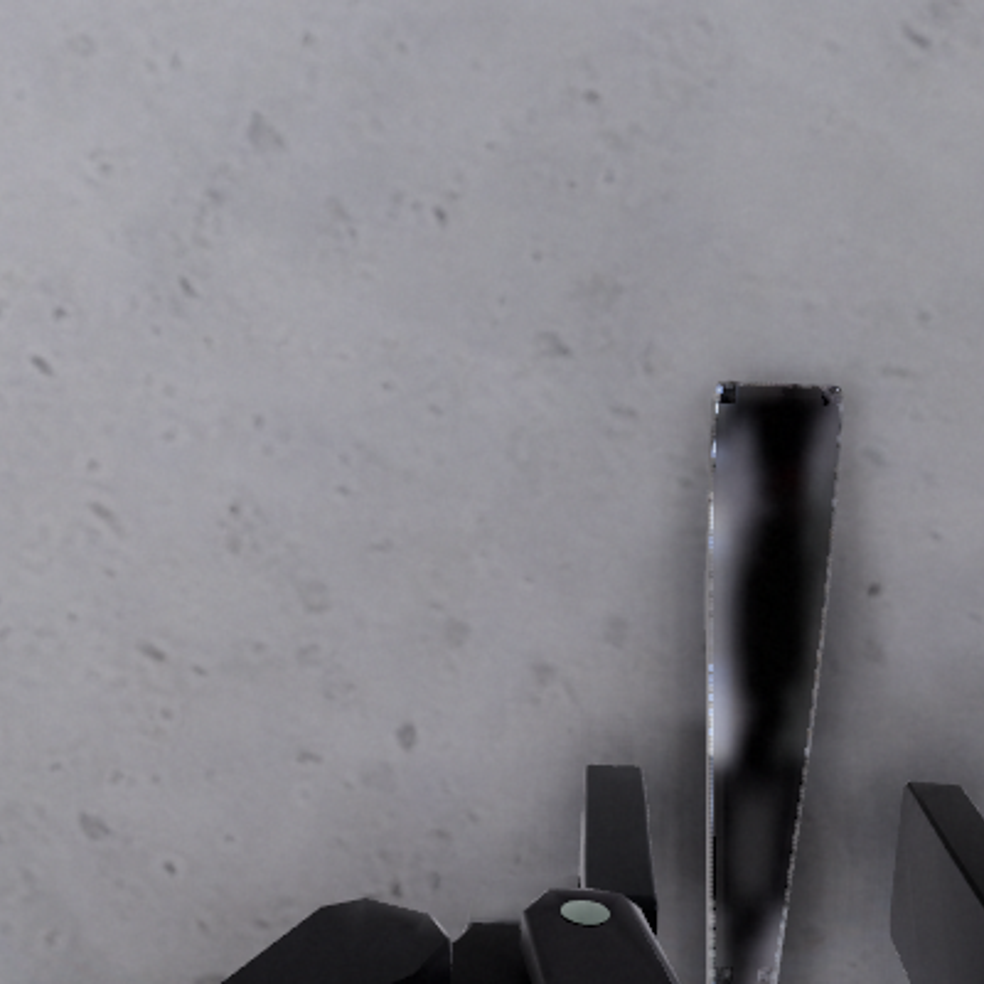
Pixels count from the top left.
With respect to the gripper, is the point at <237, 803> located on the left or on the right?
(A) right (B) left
B

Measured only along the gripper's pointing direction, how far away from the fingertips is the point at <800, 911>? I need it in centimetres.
0.6 cm

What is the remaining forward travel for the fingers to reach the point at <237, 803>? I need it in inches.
0.2 in

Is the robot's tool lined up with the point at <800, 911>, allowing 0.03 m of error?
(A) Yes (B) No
A

